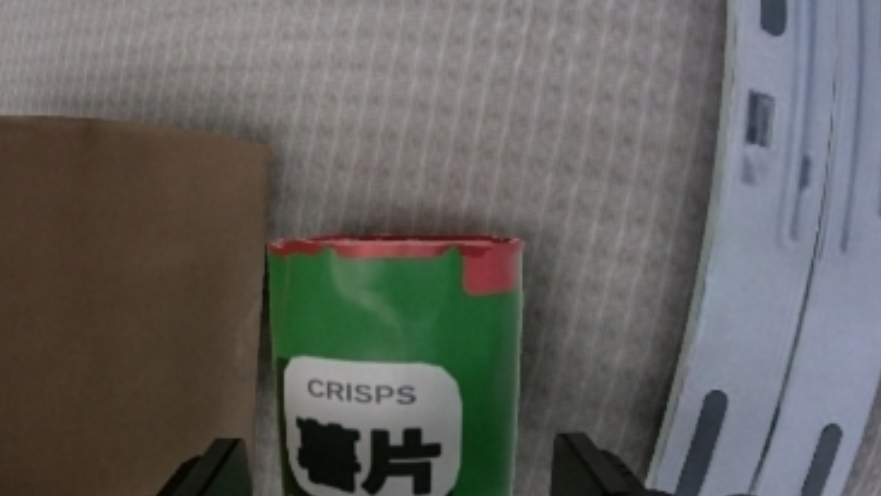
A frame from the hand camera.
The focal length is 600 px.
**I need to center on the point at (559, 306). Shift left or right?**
right

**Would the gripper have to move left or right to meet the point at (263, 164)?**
left

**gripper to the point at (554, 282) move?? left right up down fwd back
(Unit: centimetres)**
right 4.6, up 4.4 and forward 3.4

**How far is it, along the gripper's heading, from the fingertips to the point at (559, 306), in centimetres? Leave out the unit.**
3.3

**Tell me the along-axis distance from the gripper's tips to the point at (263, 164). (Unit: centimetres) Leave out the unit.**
5.9

